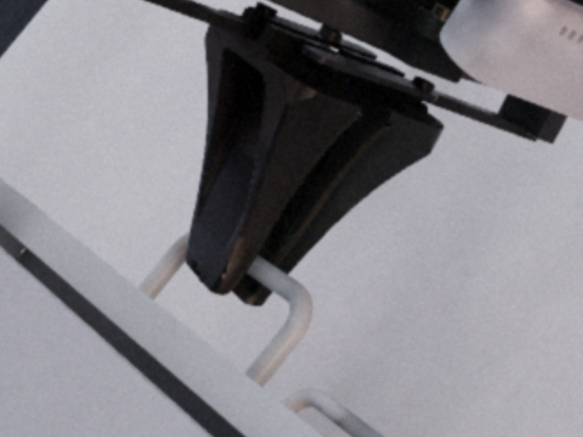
camera range to the surface at (42,430) ... 0.361 m
depth of the surface at (227,219) ... 0.434 m
the surface at (58,420) observed depth ... 0.360 m
the surface at (512,301) depth from viewpoint ... 0.773 m
range to the surface at (234,285) ... 0.436 m
the surface at (112,145) z distance from camera ... 1.069 m
